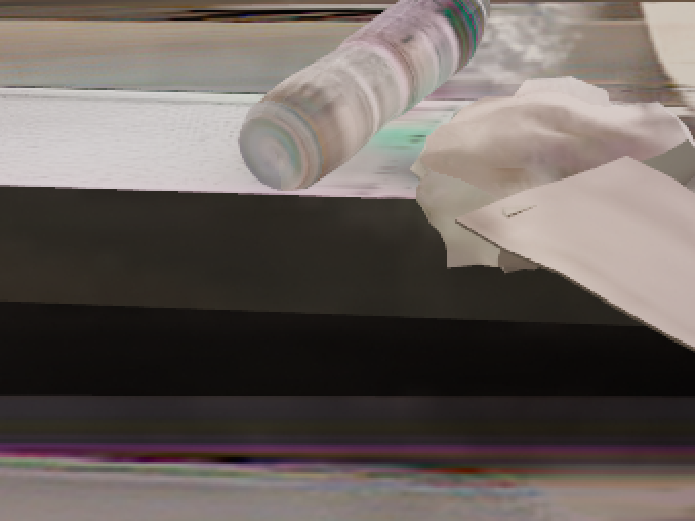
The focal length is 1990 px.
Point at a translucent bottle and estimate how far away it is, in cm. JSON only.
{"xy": [415, 39], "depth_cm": 80.6}
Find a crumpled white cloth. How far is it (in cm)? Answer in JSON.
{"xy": [661, 255], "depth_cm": 70.9}
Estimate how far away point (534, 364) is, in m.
0.838
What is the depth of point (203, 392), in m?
0.864
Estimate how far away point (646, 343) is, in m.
0.826
